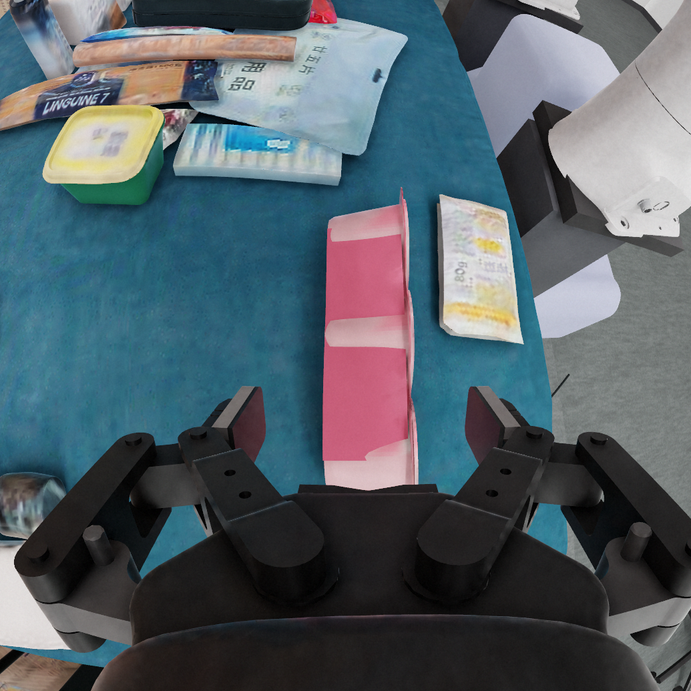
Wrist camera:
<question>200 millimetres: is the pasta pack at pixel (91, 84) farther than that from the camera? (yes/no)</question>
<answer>yes</answer>
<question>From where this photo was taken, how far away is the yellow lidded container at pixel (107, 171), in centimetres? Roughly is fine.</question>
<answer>approx. 24 centimetres</answer>
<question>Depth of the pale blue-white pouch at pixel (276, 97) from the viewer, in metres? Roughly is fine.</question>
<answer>approx. 0.32 metres</answer>
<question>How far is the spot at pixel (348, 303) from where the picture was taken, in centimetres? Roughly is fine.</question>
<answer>approx. 25 centimetres</answer>
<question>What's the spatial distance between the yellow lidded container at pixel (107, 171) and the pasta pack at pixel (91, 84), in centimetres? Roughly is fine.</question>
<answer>approx. 17 centimetres</answer>
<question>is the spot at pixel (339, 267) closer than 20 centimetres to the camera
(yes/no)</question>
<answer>no</answer>
